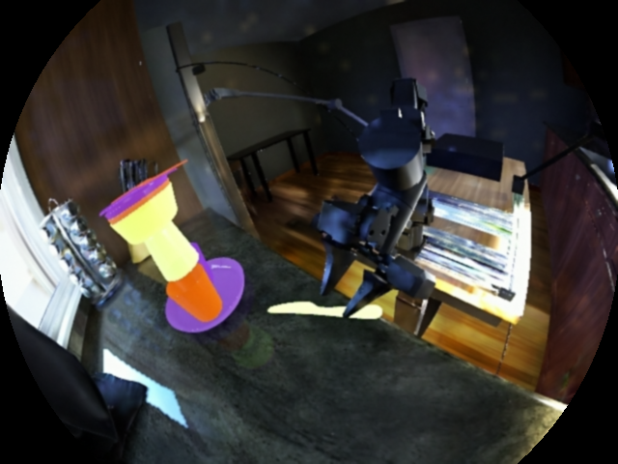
What's the camera's distance to the surface at (421,89)? Answer in m. Just the number.
0.337
Say the depth of the orange cup near (200,300). Answer in m. Just the number.
0.289
Which is the far one, the surface at (481,165) or the yellow cup near (176,267)?
surface at (481,165)
Using depth, how far is the yellow cup near (176,267) from the yellow bowl near (127,227)? Answer in m. Just the number.
0.101
The yellow bowl near (127,227) and the surface at (421,270): which of them is farther from the lens?
yellow bowl near (127,227)
Estimate the camera's range to the pale yellow knife near (295,306). Answer in m. Just the number.
0.315
How far off is the surface at (419,292) from whoever took this picture? Answer in m. Just the number.
0.181
